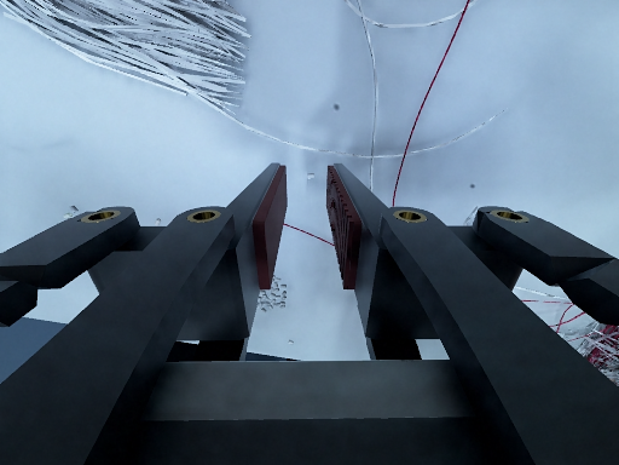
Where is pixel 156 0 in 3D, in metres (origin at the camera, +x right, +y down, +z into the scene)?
(-0.064, -0.097, 0.100)

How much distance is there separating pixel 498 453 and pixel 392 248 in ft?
0.089

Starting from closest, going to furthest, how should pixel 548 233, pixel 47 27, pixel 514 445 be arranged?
pixel 514 445
pixel 548 233
pixel 47 27

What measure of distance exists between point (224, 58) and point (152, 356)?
0.448 ft

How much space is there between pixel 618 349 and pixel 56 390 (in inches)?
13.62

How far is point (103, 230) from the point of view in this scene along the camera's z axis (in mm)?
40

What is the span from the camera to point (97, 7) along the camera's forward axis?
106 millimetres

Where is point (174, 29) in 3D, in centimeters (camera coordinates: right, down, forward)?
(-6.0, -9.1, 10.7)

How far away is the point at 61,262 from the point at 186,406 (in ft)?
0.095

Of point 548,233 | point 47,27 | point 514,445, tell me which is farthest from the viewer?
point 47,27

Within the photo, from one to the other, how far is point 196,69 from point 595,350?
1.240 feet

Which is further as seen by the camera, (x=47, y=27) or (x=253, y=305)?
(x=47, y=27)

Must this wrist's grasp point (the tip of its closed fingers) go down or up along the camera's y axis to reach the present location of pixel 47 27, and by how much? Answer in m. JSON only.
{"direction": "up", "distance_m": 0.071}

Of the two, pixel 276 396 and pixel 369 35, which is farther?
pixel 369 35

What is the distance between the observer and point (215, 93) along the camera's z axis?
12.3cm

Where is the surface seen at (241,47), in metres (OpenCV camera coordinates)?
(-0.033, -0.090, 0.116)

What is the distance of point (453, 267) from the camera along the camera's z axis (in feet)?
0.102

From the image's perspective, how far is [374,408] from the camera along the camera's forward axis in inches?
0.80

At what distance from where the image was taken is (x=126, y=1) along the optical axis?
0.323 feet

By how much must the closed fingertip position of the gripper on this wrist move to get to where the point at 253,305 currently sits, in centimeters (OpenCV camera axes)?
(-1.2, 4.1, -6.3)

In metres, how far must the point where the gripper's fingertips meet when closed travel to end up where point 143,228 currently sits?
0.081

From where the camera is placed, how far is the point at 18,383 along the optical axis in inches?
0.69

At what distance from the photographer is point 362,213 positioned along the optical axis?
6.0 cm

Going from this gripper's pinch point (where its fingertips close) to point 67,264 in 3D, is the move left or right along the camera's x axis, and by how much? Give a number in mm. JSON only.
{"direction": "left", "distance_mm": 33}

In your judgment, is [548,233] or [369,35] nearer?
[548,233]

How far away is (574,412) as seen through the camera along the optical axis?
1.6 cm

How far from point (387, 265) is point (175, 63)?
0.459 feet
